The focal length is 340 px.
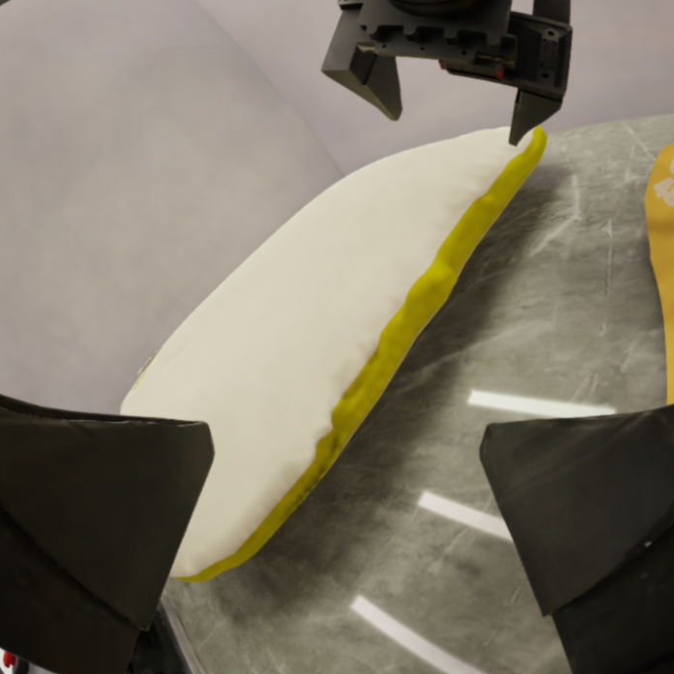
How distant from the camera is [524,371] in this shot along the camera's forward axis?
0.178 m

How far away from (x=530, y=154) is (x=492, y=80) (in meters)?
0.187

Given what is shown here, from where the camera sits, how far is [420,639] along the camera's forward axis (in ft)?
0.348

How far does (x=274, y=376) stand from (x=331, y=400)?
0.132ft

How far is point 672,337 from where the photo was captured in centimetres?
11.9

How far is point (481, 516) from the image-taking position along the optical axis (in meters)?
0.136

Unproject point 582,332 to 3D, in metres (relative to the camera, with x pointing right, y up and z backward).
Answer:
(0.145, 0.004, -0.166)

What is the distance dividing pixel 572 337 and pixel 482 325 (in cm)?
6.8

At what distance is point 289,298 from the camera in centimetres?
23.0

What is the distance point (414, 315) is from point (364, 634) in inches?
7.03

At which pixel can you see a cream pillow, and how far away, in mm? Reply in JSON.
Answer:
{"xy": [253, 352], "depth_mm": 212}

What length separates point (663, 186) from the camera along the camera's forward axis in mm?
150

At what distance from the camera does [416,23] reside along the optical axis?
0.366ft

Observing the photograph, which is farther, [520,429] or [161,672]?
[161,672]

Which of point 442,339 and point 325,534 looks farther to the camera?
point 442,339

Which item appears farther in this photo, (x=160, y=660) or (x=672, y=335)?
(x=160, y=660)

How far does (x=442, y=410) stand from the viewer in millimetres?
197

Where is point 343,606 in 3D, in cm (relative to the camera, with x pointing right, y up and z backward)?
(0.3, -13.9, -13.9)
